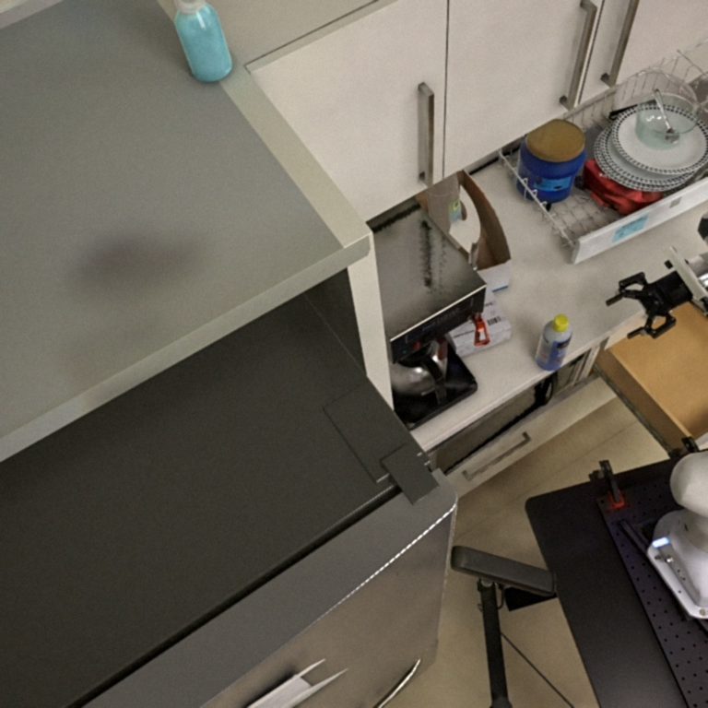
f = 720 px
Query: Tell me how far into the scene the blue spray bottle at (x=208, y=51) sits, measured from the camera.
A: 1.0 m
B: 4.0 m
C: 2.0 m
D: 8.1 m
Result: A: 1.0 m
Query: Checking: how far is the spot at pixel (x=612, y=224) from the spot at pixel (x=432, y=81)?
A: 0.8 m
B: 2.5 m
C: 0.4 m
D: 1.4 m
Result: A: 0.8 m
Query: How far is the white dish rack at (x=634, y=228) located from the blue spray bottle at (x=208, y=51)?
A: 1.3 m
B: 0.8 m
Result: A: 1.3 m
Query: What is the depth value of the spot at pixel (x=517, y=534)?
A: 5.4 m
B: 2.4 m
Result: B: 2.4 m
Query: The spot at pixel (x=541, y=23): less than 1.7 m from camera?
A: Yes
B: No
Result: A: Yes
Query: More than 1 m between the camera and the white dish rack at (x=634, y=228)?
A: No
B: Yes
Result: B: Yes
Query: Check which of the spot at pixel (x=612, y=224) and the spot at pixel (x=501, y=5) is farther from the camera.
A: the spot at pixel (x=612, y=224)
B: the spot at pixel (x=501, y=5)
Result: A: the spot at pixel (x=612, y=224)
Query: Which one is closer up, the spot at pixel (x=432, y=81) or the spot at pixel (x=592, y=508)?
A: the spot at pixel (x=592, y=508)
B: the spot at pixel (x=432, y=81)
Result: B: the spot at pixel (x=432, y=81)
